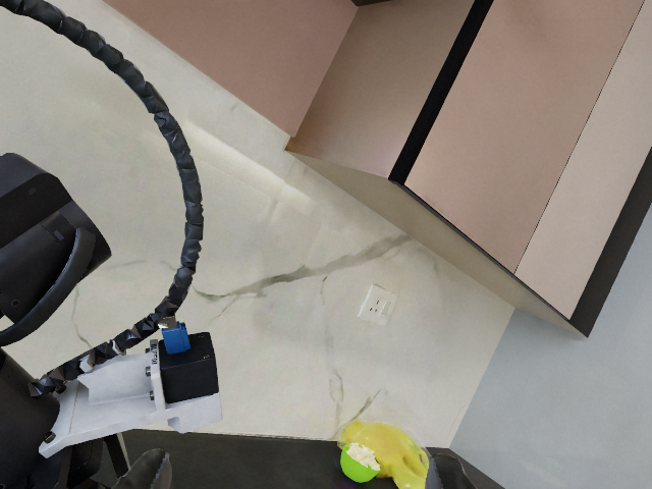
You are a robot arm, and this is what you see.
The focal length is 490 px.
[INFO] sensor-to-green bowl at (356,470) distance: 1.10 m
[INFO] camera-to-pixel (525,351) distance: 1.75 m
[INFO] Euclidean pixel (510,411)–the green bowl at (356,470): 0.85 m
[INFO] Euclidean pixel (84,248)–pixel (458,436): 1.81 m
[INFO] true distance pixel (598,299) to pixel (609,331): 0.12 m
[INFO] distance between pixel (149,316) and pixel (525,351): 1.72 m
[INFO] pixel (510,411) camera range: 1.71 m
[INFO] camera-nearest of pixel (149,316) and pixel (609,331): pixel (149,316)
